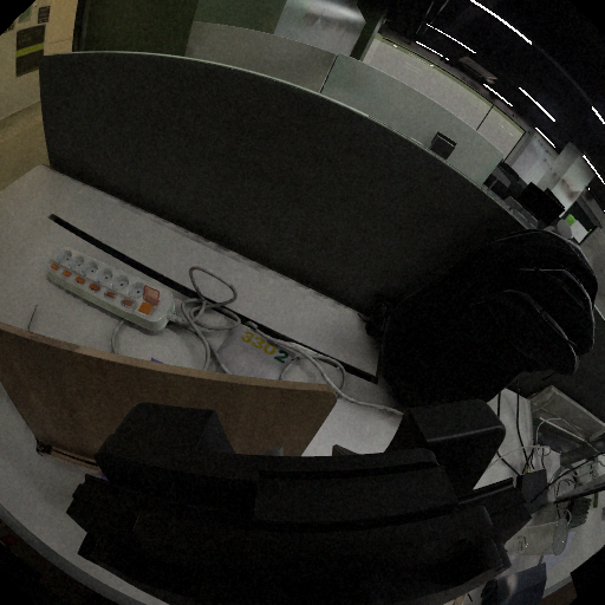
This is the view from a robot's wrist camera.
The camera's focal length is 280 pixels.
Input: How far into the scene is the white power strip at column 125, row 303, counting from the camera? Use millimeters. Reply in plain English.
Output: The camera sees the white power strip at column 125, row 303 at a depth of 424 millimeters.
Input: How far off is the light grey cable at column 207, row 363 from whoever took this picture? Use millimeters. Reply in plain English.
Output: The distance between the lens and the light grey cable at column 207, row 363 is 429 millimeters.
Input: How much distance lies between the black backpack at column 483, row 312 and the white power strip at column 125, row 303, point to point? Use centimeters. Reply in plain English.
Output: The estimated distance from the white power strip at column 125, row 303 to the black backpack at column 483, row 312 is 62.0 centimeters.
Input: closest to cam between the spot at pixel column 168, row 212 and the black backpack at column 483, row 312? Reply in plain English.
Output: Between the spot at pixel column 168, row 212 and the black backpack at column 483, row 312, the one more in the foreground is the black backpack at column 483, row 312.
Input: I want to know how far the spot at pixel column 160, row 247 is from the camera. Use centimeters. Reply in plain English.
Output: Measured from the camera, the spot at pixel column 160, row 247 is 57.6 centimeters away.
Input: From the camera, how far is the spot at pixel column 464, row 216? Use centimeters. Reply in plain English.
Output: The distance from the camera to the spot at pixel column 464, row 216 is 42.5 centimeters.
